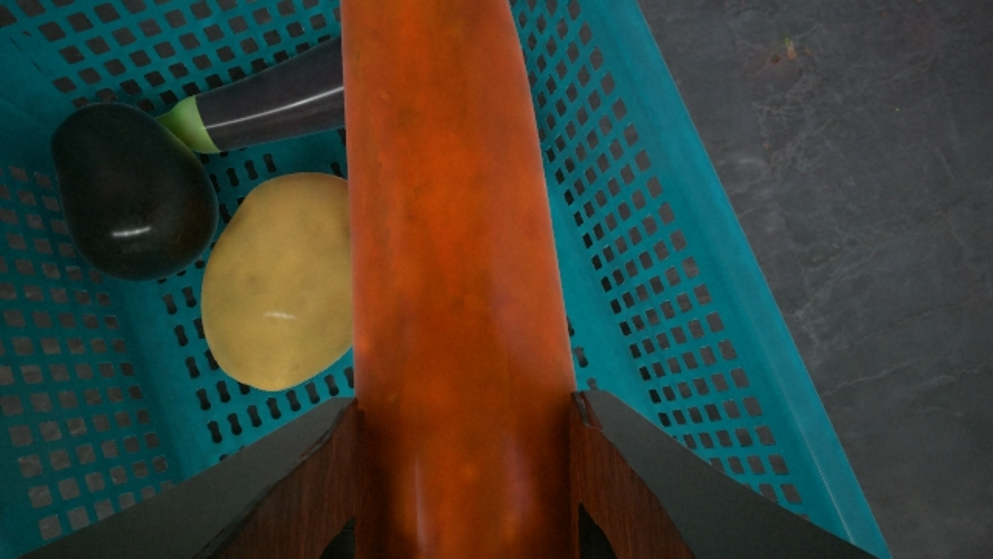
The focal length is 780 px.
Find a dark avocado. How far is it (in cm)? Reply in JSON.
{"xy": [103, 170], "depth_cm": 29.9}
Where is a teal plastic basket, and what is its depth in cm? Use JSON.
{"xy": [587, 311], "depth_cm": 35.5}
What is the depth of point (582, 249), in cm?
35.0
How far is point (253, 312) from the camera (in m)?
0.294
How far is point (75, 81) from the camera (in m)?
0.316
